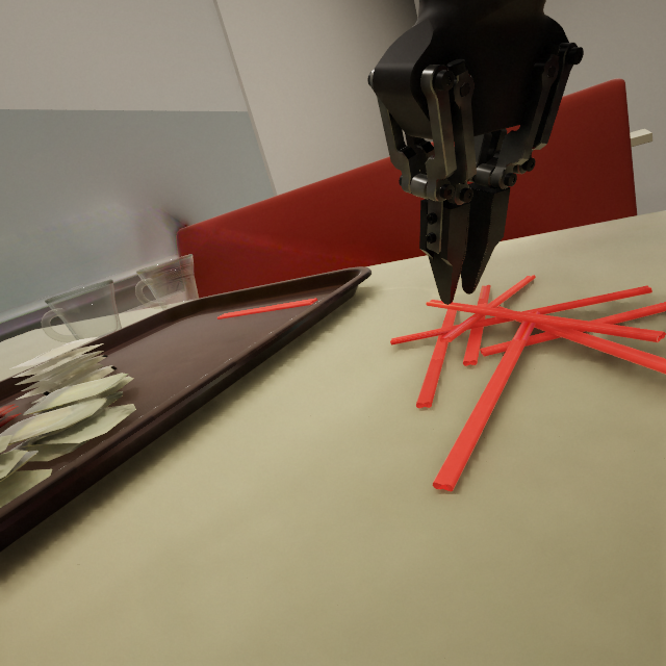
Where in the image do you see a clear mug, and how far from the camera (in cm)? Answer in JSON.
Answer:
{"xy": [168, 279], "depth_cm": 63.3}

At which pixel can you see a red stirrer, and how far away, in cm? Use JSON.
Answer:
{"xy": [566, 324], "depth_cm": 19.4}

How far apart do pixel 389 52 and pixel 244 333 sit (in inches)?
10.38

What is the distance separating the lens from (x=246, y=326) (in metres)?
0.414

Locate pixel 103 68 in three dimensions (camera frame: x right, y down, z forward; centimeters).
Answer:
(-78.9, -91.1, 149.6)

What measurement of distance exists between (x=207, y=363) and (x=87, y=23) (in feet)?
5.640

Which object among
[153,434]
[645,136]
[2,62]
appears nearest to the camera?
[153,434]

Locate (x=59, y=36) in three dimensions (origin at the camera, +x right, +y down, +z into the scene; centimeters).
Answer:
(-87.0, -94.3, 138.6)

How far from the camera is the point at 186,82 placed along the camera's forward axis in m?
1.781

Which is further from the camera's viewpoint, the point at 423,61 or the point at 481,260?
the point at 481,260

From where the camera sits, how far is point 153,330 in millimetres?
531

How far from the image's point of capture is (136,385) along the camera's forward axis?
12.87 inches

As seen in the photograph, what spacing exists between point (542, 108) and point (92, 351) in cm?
46.6

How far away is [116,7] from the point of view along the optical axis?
1551mm

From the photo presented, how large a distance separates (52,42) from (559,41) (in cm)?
172.2

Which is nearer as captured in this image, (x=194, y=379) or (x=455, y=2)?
(x=455, y=2)

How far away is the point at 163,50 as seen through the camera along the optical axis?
1.702m

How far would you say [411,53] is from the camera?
0.162 m

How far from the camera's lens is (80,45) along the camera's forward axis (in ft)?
4.718

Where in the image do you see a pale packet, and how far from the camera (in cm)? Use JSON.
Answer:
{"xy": [21, 434], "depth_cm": 23.6}
